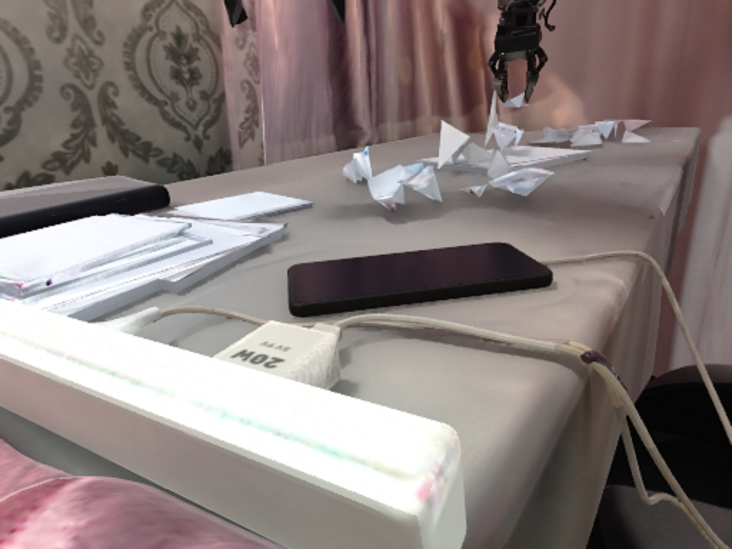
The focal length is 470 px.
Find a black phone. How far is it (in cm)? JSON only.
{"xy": [466, 280], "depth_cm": 26.3}
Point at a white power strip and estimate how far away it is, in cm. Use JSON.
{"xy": [293, 482], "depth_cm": 9.7}
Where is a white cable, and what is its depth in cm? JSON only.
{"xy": [624, 398], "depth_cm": 19.3}
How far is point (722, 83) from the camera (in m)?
1.055
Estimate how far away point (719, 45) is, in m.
1.043
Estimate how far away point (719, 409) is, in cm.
29.7
